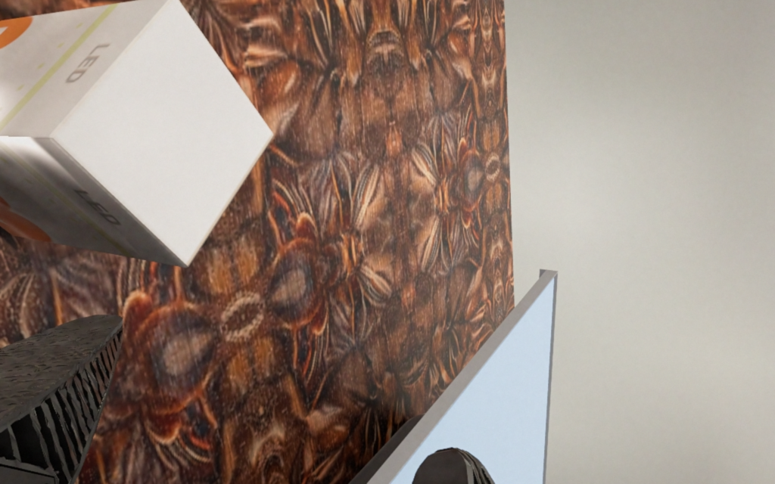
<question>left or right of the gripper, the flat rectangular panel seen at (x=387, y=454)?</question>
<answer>It's right for the flat rectangular panel seen at (x=387, y=454).</answer>
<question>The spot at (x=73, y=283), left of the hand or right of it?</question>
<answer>Left.</answer>
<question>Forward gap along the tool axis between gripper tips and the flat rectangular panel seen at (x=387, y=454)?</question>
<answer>The flat rectangular panel seen at (x=387, y=454) is 20.1 cm ahead.</answer>
